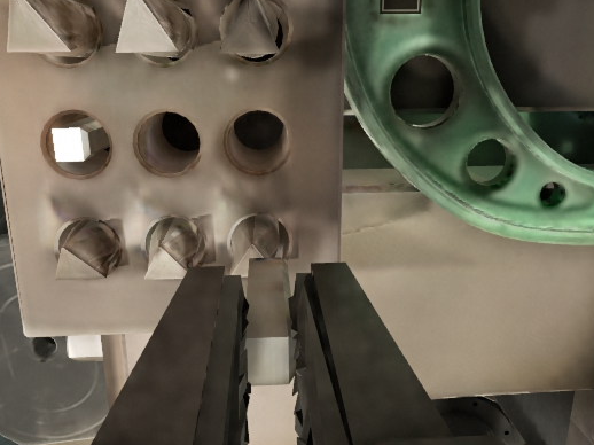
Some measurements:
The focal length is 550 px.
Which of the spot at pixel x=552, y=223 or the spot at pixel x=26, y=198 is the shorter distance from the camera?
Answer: the spot at pixel x=26, y=198
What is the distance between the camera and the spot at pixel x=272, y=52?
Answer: 3.4 inches
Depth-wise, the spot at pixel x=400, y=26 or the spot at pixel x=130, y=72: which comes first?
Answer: the spot at pixel x=130, y=72
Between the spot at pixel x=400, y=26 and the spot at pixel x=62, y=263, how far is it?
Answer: 4.0 inches
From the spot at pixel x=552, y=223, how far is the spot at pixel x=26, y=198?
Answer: 5.5 inches
